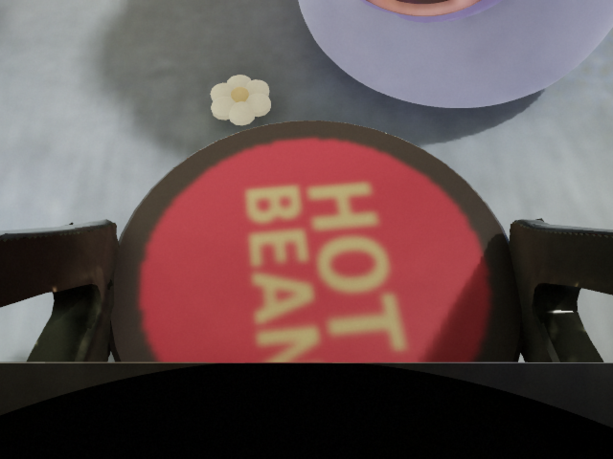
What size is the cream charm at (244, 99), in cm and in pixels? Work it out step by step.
Actual size ≈ 1.9 cm
Edge pixels: (211, 99), (270, 99)
Size in the image = 270 - 211 = 59 px
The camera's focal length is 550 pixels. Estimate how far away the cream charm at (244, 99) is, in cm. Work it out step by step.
Depth = focal length · actual size / size in the image = 550 · 1.9 / 59 = 17.7 cm
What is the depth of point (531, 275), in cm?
8.6
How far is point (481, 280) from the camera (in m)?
0.093
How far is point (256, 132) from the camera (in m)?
0.111
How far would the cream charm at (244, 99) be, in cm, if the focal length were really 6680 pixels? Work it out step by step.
Depth = focal length · actual size / size in the image = 6680 · 1.9 / 59 = 215.1 cm
